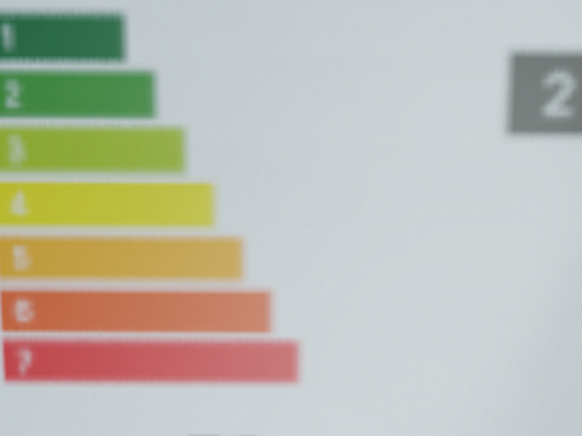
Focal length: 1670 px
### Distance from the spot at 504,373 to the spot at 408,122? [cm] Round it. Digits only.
2

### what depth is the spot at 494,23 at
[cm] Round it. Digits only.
11

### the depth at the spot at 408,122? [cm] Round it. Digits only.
11

